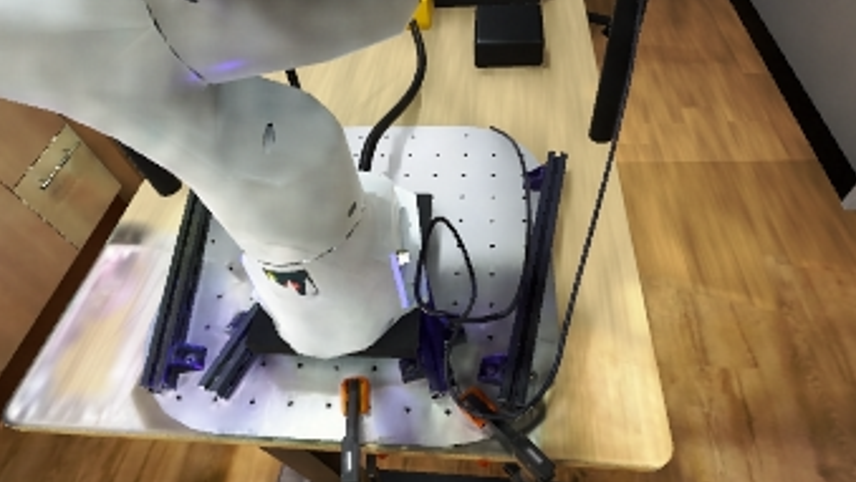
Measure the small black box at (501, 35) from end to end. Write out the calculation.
Actual span ≈ 11.3 cm
Edge pixels: (475, 35), (545, 35)
Apparent span = 545 - 475 = 70 px
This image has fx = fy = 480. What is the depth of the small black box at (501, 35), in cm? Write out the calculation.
Depth = focal length · actual span / apparent span = 480 · 11.3 / 70 = 77.5 cm
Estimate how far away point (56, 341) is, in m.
0.559
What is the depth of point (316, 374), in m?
0.503
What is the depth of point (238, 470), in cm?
123.3
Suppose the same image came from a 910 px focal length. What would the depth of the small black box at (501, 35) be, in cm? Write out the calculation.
Depth = focal length · actual span / apparent span = 910 · 11.3 / 70 = 146.9 cm
